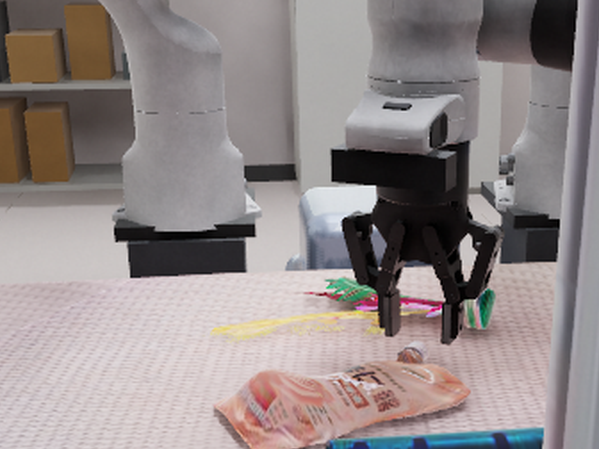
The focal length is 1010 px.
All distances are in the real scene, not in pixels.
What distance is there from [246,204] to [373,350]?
0.503 meters

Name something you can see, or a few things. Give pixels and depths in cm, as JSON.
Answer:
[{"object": "orange spout pouch", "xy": [341, 396], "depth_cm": 76.1}]

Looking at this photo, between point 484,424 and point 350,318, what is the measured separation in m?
0.234

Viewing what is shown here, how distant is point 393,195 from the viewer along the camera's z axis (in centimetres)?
79.1

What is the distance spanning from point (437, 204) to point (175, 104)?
0.531m

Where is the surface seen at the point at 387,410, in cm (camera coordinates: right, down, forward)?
(6.6, 14.0, 74.9)

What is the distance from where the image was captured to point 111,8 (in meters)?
1.230

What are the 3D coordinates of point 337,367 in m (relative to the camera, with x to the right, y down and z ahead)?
(0.032, 0.122, 0.855)

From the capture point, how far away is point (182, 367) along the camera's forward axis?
0.868 metres

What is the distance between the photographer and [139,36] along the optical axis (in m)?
1.224

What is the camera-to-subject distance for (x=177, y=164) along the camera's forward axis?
4.109 feet

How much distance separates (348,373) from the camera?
2.607ft

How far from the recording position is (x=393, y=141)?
724 millimetres

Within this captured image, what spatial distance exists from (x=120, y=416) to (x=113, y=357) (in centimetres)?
12.4

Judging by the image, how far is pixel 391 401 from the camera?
75.7 cm
